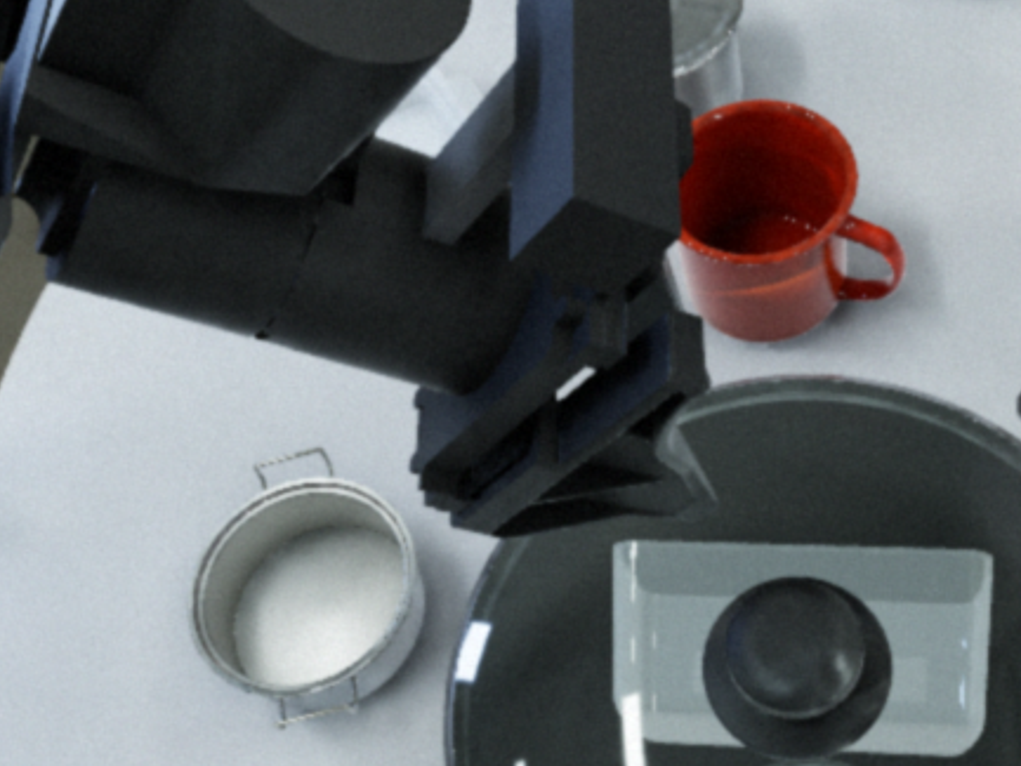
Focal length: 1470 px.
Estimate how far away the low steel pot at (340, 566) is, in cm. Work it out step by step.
Physical size ≈ 9.9 cm
Edge pixels: (224, 678), (386, 501)
Apparent size = √((386 - 224)² + (678 - 501)²) = 240 px
Distance from the camera = focal length · physical size / apparent size = 1470 · 9.9 / 240 = 60.6 cm
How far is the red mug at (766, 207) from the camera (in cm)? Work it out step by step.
Physical size ≈ 11.1 cm
Edge pixels: (721, 106), (818, 323)
Apparent size = √((818 - 721)² + (323 - 106)²) = 238 px
Distance from the camera = focal length · physical size / apparent size = 1470 · 11.1 / 238 = 68.6 cm
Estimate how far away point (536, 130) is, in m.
0.30
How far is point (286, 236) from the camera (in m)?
0.33
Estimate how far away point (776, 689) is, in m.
0.45
